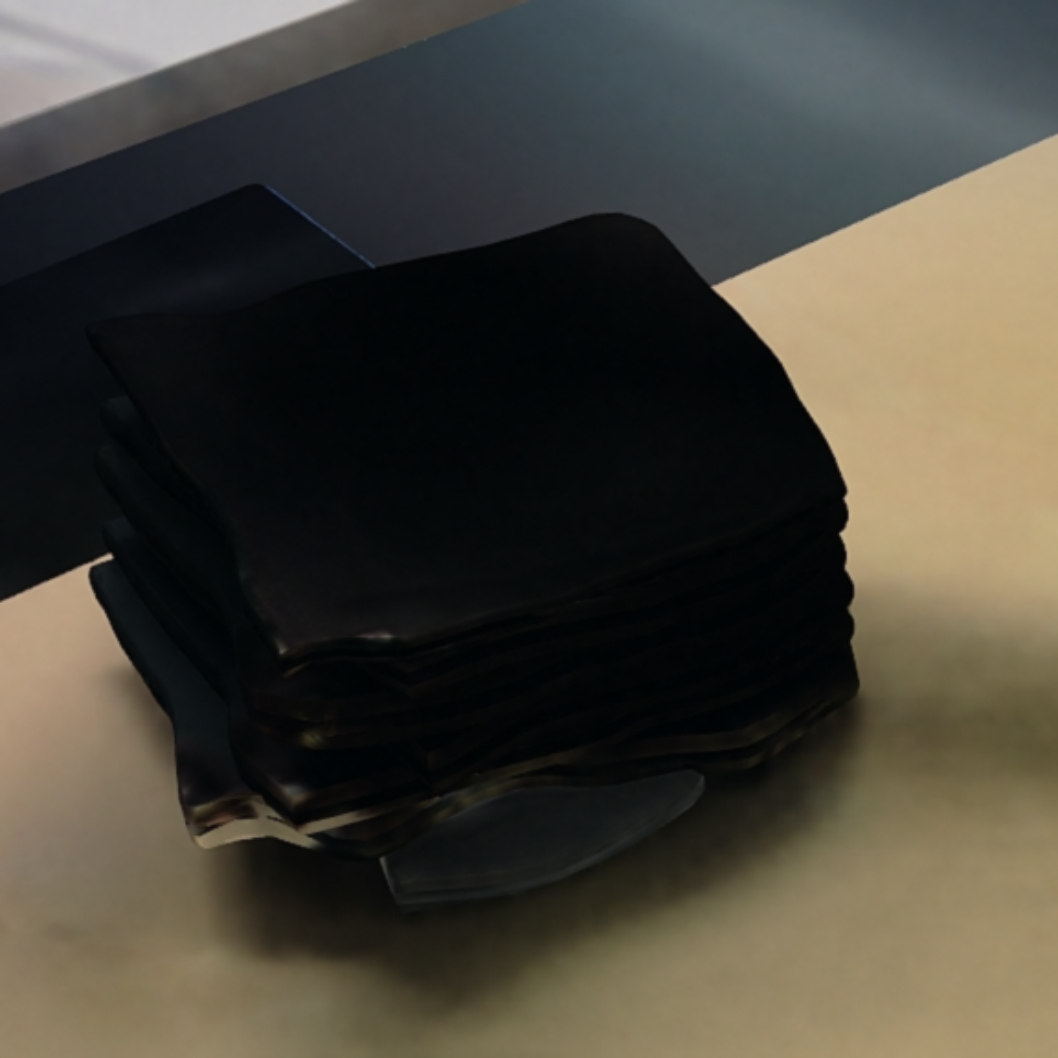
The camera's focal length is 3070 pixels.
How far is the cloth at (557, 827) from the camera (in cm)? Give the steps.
Physical span: about 9.5 cm
Endpoints: (389, 883), (703, 779)
Apparent span = sqrt((703 - 389)^2 + (883 - 779)^2) = 331 px
Depth = focal length * physical span / apparent span = 3070 * 9.5 / 331 = 88.1 cm
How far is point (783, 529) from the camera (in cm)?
82.8
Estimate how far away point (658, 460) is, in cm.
84.2
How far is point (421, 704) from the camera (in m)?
0.815
